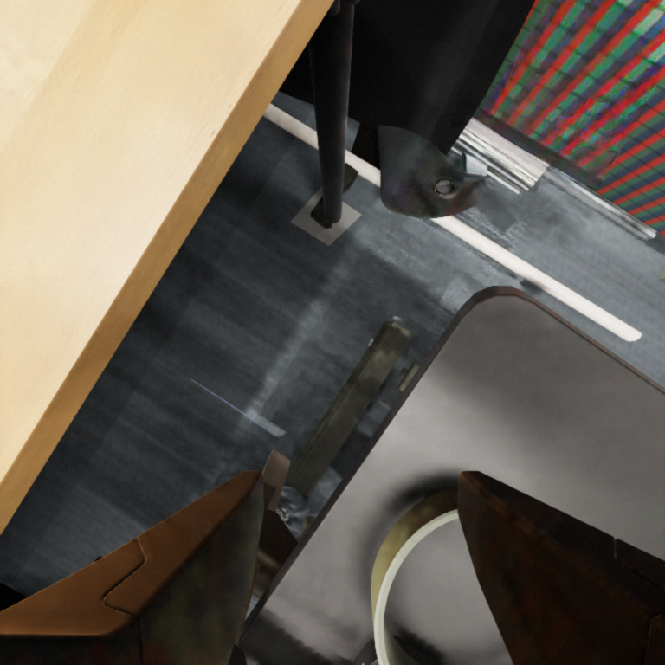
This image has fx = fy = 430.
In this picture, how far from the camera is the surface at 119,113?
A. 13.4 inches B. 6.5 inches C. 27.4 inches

B.

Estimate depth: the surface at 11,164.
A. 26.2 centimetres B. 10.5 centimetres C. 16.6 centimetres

C.

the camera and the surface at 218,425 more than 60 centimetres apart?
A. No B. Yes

B.

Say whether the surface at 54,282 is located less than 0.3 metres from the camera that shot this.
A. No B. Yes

B.

